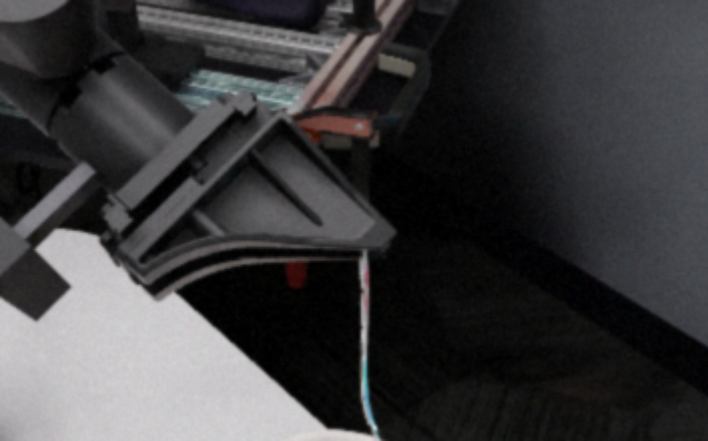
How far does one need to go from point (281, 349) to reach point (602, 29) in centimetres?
91.0

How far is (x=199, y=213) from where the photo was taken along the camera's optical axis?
1.311 ft

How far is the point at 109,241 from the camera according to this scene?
39.7 cm

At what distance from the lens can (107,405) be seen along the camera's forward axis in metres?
0.774

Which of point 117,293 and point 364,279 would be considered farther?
point 117,293

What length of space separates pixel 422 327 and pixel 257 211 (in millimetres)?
1581

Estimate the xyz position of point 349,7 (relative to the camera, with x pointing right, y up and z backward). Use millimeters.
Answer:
(-6, 272, -1145)

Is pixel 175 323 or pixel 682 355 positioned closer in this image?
pixel 175 323

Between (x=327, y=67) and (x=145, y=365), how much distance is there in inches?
15.84

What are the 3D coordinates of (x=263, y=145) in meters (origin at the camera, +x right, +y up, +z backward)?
(-0.043, 0.035, -0.420)

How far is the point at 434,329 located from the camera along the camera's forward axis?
196.1cm

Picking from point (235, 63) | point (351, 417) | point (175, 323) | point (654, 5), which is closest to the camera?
point (175, 323)

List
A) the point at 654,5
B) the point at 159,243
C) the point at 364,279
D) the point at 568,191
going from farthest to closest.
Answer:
1. the point at 568,191
2. the point at 654,5
3. the point at 364,279
4. the point at 159,243

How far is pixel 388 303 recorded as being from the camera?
2028 millimetres

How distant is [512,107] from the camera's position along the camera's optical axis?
6.366 feet

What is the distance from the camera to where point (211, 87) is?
974 millimetres

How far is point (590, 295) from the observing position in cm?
196.3

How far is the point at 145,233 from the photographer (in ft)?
1.274

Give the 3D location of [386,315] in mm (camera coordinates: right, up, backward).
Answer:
(72, -215, -1995)

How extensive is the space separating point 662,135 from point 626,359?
0.509 m

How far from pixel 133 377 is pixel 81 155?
429 mm

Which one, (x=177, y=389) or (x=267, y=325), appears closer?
(x=177, y=389)

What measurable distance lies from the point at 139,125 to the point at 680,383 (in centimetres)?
167.3
